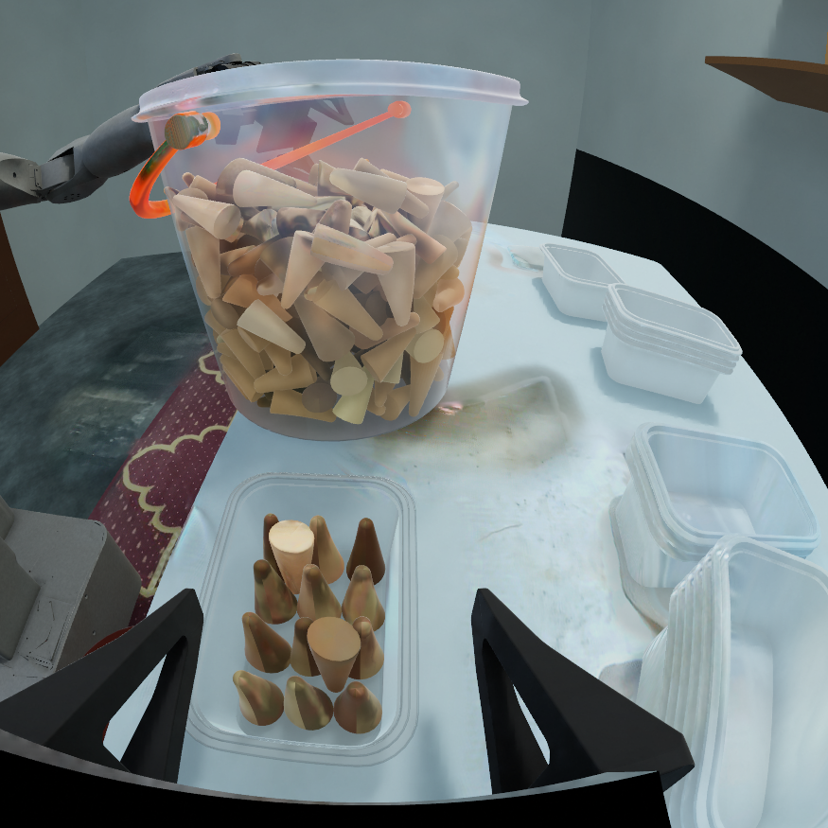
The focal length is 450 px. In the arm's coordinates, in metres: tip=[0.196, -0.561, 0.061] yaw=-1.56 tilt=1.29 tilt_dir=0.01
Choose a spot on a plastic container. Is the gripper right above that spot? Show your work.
Plastic container: pixel (583, 295)
Spot straight below the gripper: (335, 628)
Gap right in the picture ≈ 0.210 m
Gap up in the picture ≈ 0.305 m
Picture right, in the arm's axes = (cos(yaw), sin(yaw)) = (cos(-1.56), sin(-1.56)) = (0.011, -1.000)
Picture up, in the arm's axes = (-sin(yaw), cos(yaw)) = (1.000, 0.011)
Move = gap right × picture right + gap up × picture up = 0.210 × (0.011, -1.000) + 0.305 × (1.000, 0.011) = (0.307, -0.207) m
New position = tip + move = (0.196, -0.561) + (0.307, -0.207) = (0.503, -0.768) m
Distance to move = √(0.307² + (-0.207)²) = 0.370 m
Lined up (within 0.02 m)? 0.370 ≥ 0.02, so no
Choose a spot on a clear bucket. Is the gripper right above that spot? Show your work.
Clear bucket: pixel (364, 179)
Spot straight below the gripper: (335, 628)
Gap right in the picture ≈ 0.008 m
Gap up in the picture ≈ 0.116 m
Picture right, in the arm's axes = (cos(yaw), sin(yaw)) = (cos(-1.56), sin(-1.56)) = (0.011, -1.000)
Picture up, in the arm's axes = (-sin(yaw), cos(yaw)) = (1.000, 0.011)
Move = gap right × picture right + gap up × picture up = 0.008 × (0.011, -1.000) + 0.116 × (1.000, 0.011) = (0.116, -0.007) m
New position = tip + move = (0.196, -0.561) + (0.116, -0.007) = (0.312, -0.568) m
Distance to move = √(0.116² + (-0.007)²) = 0.116 m
Lined up (within 0.02 m)? 0.116 ≥ 0.02, so no
